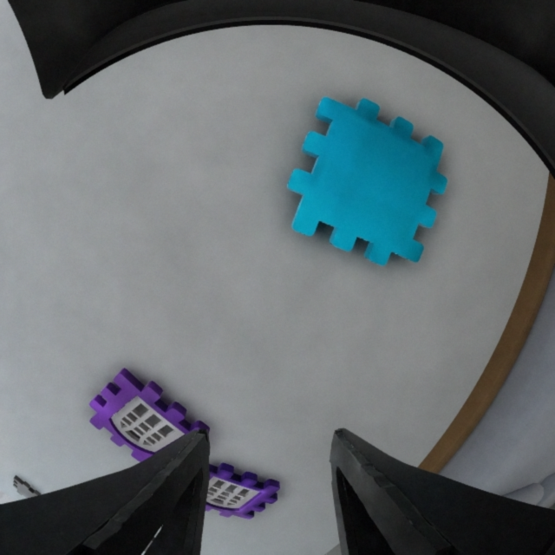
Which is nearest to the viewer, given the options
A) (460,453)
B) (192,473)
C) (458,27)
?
(458,27)

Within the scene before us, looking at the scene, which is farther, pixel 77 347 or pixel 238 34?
pixel 77 347

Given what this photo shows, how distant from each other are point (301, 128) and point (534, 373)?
941 mm

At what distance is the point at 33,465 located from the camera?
0.127 meters

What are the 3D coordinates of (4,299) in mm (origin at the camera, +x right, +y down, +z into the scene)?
(-140, 11, 93)

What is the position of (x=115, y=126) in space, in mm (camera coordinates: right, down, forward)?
(-60, -56, 80)

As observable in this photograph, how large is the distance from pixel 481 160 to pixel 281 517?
230 millimetres

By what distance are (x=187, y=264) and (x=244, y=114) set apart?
0.055 metres

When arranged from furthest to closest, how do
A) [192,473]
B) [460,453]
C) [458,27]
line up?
[460,453] > [192,473] > [458,27]

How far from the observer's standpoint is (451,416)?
0.120 metres

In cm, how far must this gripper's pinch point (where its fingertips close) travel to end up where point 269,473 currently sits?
6.2

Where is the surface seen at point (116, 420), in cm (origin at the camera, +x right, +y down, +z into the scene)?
(-7.8, 6.9, 10.7)

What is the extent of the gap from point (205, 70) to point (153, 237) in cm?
6.3

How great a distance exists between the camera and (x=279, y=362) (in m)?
0.105

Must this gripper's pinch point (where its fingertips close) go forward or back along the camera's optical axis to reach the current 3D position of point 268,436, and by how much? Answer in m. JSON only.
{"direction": "forward", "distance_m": 0.033}

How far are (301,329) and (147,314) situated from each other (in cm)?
5.9

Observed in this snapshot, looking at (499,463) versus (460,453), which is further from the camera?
(460,453)

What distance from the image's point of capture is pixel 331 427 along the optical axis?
0.378 feet

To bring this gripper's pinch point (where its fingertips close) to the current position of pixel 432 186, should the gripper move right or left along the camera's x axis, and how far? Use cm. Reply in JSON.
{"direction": "right", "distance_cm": 5.8}

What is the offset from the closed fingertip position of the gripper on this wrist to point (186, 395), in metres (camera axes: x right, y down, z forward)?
(-0.036, -0.007, 0.025)

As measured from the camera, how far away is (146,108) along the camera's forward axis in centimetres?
7.9

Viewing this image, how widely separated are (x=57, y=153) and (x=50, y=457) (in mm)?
199

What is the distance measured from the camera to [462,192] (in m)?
0.091

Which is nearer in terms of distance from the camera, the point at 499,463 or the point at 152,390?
the point at 152,390

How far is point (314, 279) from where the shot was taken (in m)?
0.097

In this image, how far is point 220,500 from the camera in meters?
0.130

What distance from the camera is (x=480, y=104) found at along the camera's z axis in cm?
8.1
